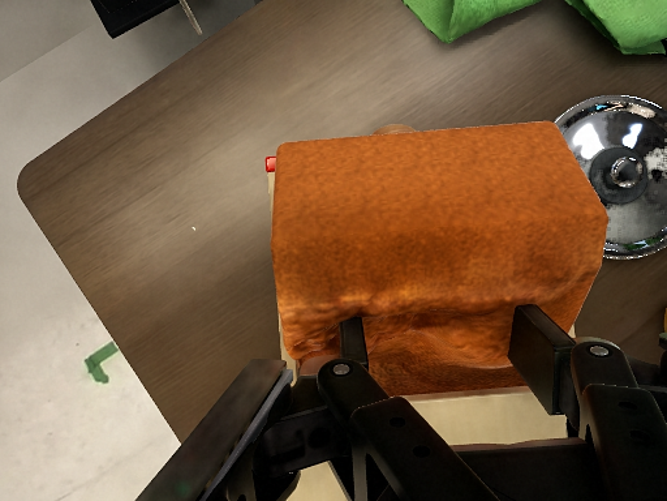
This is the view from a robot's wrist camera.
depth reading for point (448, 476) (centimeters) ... 7.7
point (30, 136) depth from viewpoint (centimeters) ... 104.6
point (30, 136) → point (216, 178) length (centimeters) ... 97.6
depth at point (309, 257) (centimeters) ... 14.4
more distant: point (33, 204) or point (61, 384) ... point (61, 384)
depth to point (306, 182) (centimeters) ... 15.8
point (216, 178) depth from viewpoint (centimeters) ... 29.3
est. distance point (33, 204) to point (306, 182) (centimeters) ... 22.3
